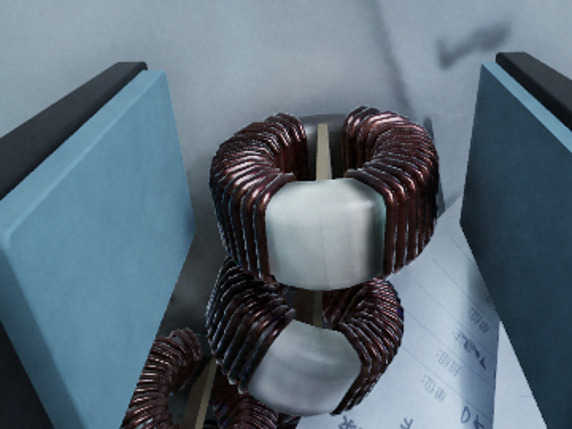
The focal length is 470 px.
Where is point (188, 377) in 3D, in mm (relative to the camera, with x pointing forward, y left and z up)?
(120, 22, -38)

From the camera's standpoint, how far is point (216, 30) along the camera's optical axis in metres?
0.082

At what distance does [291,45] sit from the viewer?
8.2 centimetres

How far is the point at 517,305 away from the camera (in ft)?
0.179

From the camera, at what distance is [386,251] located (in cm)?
6.5

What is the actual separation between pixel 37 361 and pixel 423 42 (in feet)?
0.241

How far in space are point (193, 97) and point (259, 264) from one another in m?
0.040

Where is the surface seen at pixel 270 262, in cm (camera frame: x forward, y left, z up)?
(6.9, 0.2, -0.6)

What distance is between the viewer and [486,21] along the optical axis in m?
0.077

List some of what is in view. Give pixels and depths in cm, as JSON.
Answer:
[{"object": "inductor", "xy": [309, 185], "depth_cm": 6.4}]

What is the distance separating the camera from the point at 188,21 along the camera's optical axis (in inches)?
3.22

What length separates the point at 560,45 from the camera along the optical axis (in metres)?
0.078

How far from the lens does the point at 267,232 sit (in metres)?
0.065

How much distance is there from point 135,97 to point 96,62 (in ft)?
0.127
